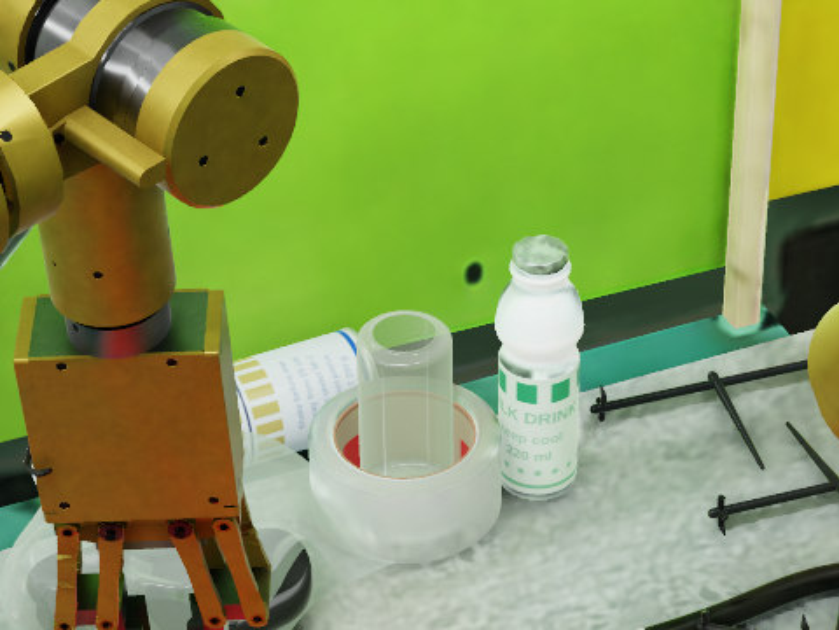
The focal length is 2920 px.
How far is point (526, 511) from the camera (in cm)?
162.7
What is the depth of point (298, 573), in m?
1.531
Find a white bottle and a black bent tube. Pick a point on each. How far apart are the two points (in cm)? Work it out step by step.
White bottle: pixel (540, 405), depth ~ 159.0 cm
Black bent tube: pixel (811, 576), depth ~ 156.5 cm
Offset across the image ~ 17.1 cm
Depth offset = 159.0 - 156.5 = 2.5 cm
Straight-line distance = sqrt(offset across the image**2 + depth offset**2) = sqrt(17.1**2 + 2.5**2) = 17.3 cm
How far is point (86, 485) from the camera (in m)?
1.210
